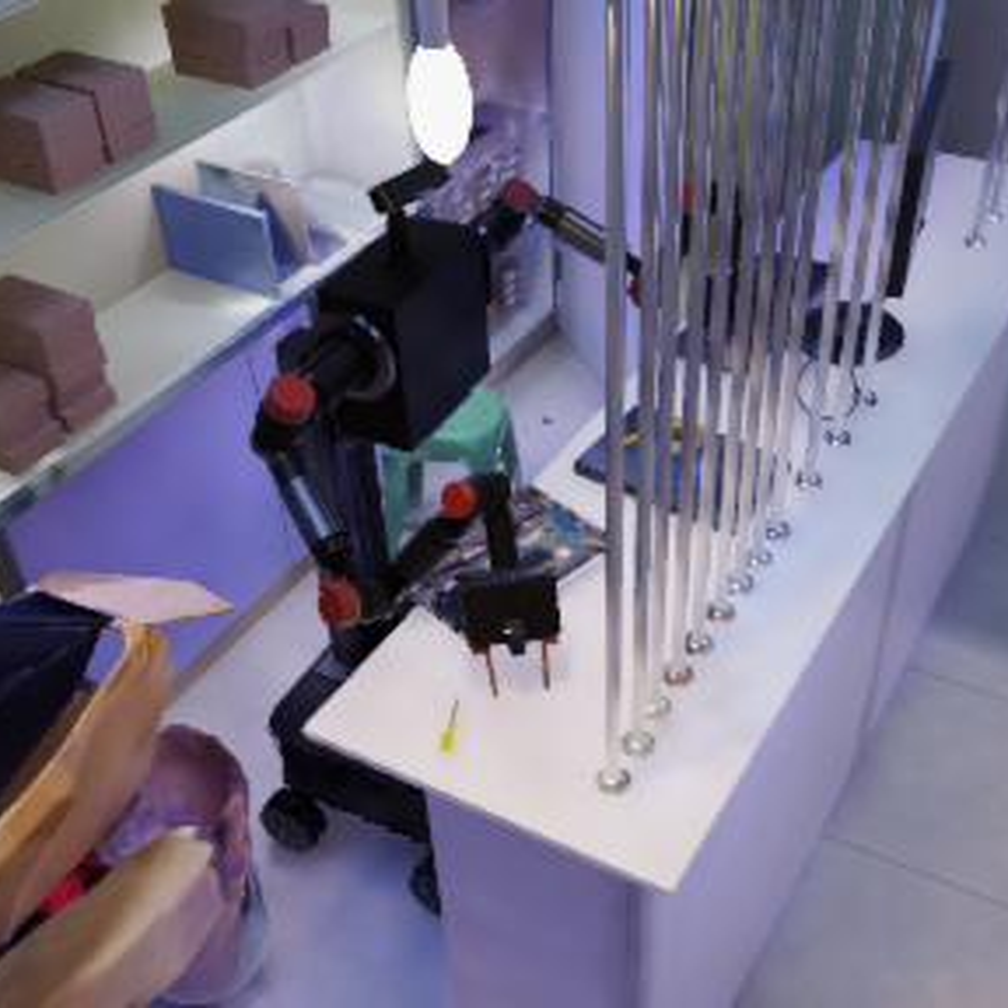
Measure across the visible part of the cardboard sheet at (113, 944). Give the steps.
Real size ≈ 21.5 cm
Endpoints: (79, 900), (155, 997)
Apparent size = √((155 - 79)² + (997 - 900)²) = 123 px
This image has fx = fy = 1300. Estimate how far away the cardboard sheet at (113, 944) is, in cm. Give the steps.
Depth = focal length · real size / apparent size = 1300 · 21.5 / 123 = 227.2 cm
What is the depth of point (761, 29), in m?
1.49
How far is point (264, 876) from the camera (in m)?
2.95
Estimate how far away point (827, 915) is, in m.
2.83
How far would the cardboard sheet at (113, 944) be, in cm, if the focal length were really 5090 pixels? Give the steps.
Depth = focal length · real size / apparent size = 5090 · 21.5 / 123 = 889.7 cm
